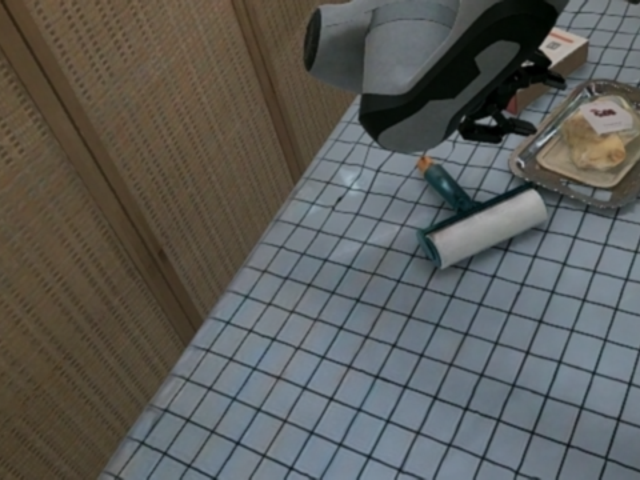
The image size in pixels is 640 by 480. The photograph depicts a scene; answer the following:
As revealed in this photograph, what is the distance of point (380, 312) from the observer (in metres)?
0.92

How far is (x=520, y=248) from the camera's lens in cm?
94.1

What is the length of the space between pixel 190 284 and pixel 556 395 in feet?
2.64

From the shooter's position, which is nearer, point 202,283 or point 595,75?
point 595,75

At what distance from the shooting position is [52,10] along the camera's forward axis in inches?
39.75

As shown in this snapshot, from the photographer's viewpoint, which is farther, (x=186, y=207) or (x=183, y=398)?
(x=186, y=207)

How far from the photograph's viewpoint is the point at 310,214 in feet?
3.54

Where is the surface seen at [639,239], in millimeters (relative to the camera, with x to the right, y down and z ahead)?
(406, -1, 908)

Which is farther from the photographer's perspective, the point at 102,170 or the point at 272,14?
the point at 272,14

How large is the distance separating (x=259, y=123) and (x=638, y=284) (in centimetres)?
91.3

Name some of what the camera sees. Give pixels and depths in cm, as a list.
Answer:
- lint roller [502,212]: 92.7 cm
- pastry bag [599,122]: 99.3 cm
- beige box lid [560,158]: 102.6 cm

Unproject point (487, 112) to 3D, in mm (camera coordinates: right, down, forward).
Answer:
(210, -160, 898)

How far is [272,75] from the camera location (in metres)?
1.56

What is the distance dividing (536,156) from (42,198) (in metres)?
0.73

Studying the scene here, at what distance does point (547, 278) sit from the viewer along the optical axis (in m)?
0.90

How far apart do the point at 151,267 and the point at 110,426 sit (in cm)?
30.5

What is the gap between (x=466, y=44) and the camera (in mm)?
567

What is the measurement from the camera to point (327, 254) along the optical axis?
3.331 feet
